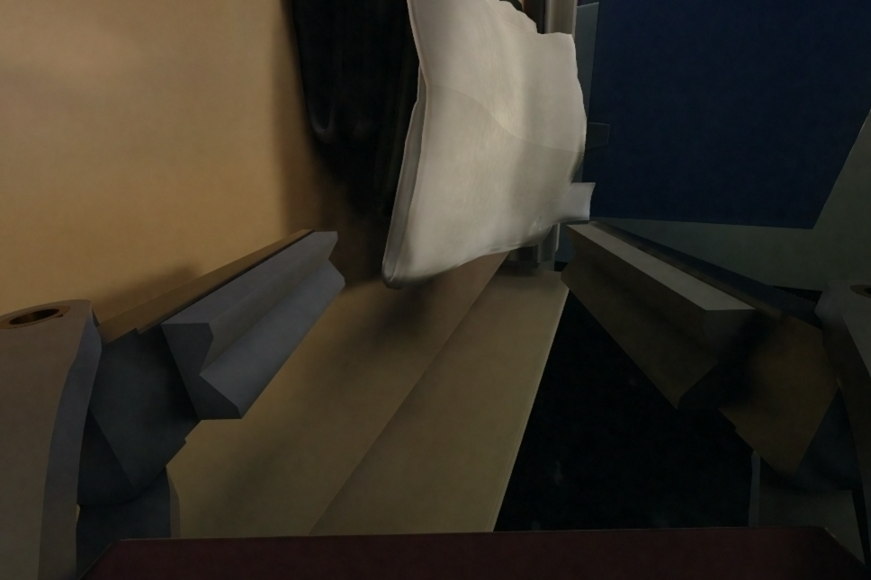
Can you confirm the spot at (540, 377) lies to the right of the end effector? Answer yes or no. yes
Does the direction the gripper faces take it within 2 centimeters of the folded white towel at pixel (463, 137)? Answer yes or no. no
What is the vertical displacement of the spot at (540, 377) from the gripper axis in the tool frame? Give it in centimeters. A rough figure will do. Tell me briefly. Around 24 centimeters down, I think.
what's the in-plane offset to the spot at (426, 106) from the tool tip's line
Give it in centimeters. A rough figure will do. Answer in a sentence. Move the gripper 1 centimeter left and 5 centimeters up.
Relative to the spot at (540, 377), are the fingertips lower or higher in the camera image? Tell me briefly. The fingertips are higher in the camera image.
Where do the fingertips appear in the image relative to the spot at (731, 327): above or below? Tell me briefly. In the image, the fingertips are above the spot at (731, 327).
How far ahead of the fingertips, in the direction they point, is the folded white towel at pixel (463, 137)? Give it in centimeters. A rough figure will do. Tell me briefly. 3 centimeters forward.
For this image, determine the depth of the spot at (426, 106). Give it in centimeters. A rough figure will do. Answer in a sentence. The spot at (426, 106) sits about 12 centimeters away.
